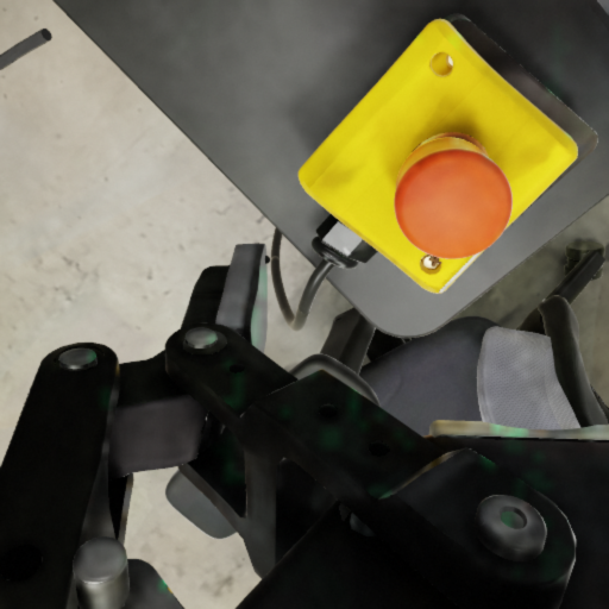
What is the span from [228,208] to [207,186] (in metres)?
0.050

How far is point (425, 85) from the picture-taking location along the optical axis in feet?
0.838

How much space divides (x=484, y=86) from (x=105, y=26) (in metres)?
0.164

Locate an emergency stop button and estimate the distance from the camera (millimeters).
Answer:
[463,188], 221 millimeters

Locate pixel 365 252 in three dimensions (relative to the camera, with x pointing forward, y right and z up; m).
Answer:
(0.316, 0.027, 0.023)

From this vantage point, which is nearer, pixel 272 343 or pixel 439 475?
pixel 439 475

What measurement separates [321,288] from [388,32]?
3.008 feet

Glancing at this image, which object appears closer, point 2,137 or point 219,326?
point 219,326

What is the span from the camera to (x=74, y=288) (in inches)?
48.78

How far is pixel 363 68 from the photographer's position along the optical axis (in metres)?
0.306

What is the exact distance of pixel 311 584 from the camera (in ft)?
0.248

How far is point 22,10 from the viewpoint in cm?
108.2

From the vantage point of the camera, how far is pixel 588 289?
1.187 metres

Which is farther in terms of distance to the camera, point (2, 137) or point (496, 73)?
point (2, 137)

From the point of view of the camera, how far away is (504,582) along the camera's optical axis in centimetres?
6.7

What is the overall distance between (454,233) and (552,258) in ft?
3.323

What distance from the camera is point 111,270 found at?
1.224 meters

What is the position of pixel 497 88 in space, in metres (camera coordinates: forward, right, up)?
(0.254, 0.069, 0.077)
